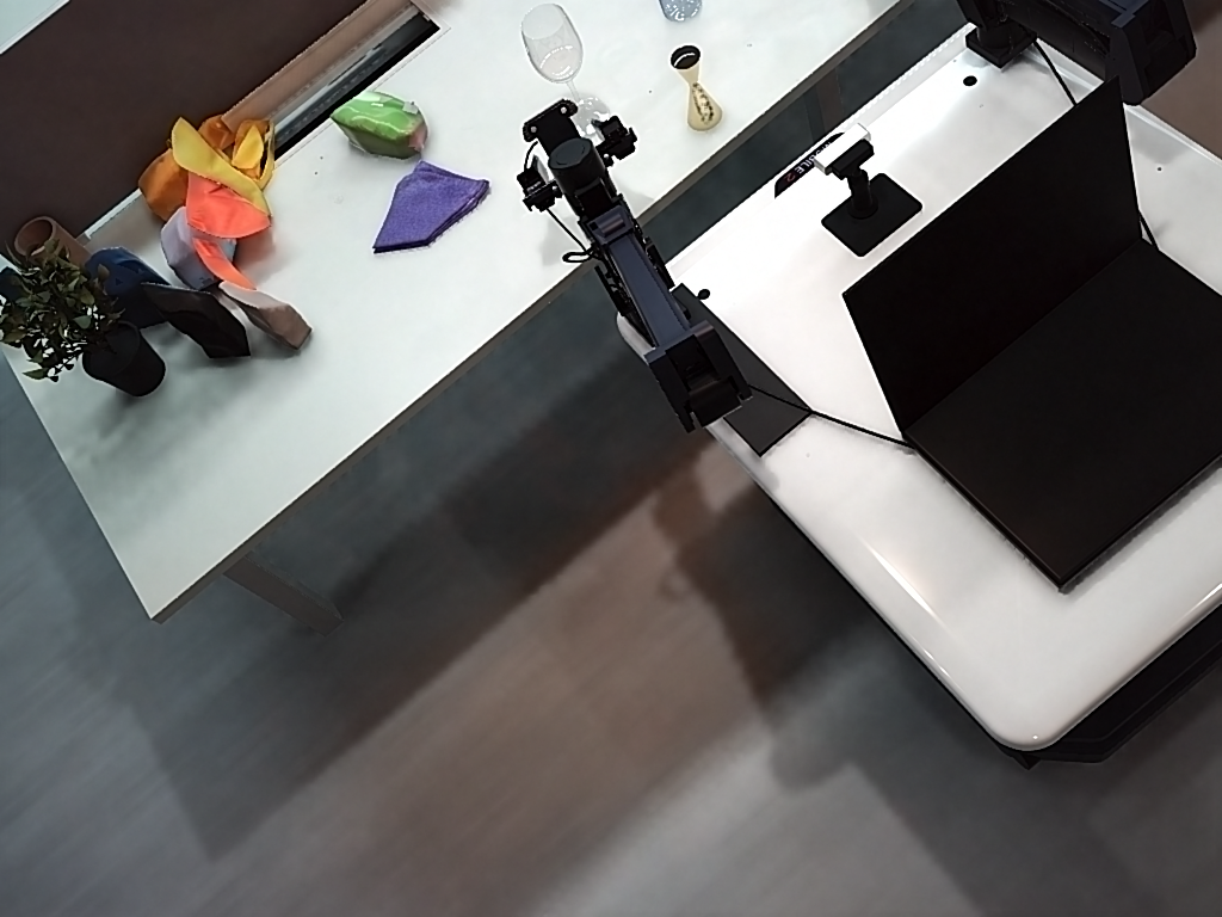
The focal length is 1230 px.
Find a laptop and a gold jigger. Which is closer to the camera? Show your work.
Laptop: at (1071, 441), depth: about 139.9 cm
Gold jigger: at (698, 109), depth: about 174.4 cm
Compare the depths: 139.9 < 174.4
Closer to the camera: laptop
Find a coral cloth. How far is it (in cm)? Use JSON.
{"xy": [199, 253], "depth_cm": 182.8}
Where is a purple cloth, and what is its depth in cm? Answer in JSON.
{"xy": [411, 214], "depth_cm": 184.6}
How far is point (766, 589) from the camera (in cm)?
224.1
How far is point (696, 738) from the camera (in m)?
2.161
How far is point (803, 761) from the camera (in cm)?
209.2
